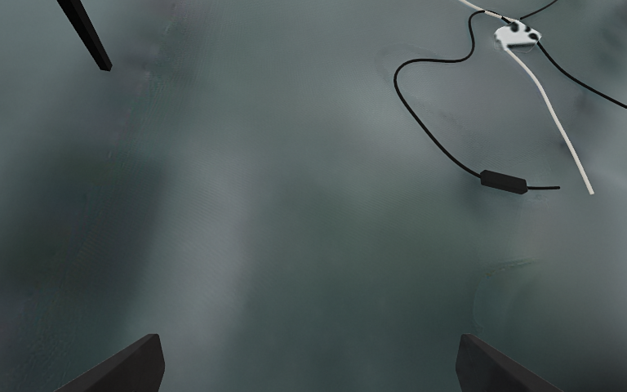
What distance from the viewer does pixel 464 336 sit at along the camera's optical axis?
0.094m

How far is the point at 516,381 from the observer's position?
7.1 cm

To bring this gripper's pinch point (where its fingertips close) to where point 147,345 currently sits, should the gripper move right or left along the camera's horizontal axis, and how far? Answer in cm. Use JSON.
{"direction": "left", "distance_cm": 4.5}

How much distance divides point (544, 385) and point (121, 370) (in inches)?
3.72

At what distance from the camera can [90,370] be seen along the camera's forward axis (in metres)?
0.075

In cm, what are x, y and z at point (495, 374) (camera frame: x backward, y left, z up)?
(-7.9, -4.4, -4.3)

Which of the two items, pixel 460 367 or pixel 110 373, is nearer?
pixel 110 373

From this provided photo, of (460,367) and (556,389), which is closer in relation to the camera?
(556,389)

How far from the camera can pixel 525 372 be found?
2.90 inches

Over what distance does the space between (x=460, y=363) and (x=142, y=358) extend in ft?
0.295

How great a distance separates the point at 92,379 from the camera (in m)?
0.071

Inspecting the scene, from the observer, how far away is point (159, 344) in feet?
0.318

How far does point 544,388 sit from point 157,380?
9.8cm

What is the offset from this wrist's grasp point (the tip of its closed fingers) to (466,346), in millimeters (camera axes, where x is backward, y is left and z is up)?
(6, -45, 3)

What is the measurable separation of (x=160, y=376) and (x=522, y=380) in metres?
0.095

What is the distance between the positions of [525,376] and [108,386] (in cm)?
9.3

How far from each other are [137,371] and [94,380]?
0.62 inches

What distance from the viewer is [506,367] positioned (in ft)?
0.249

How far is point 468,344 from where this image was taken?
92 mm

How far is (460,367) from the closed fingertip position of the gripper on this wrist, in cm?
4.5

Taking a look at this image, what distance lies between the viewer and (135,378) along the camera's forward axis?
3.30 inches

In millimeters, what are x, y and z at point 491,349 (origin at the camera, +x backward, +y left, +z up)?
(-85, -46, -40)

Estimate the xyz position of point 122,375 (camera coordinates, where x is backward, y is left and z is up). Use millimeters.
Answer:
(-78, 46, -43)
